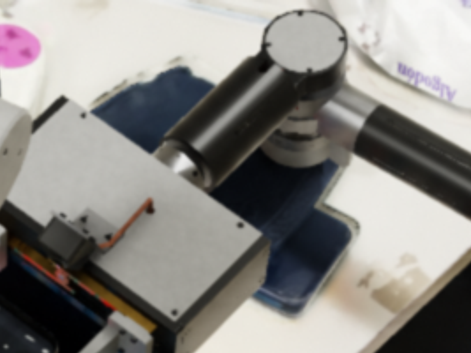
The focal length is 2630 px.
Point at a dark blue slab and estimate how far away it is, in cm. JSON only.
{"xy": [286, 281], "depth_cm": 158.7}
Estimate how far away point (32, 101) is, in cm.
162.4
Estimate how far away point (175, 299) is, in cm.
143.7
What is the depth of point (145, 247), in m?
1.454
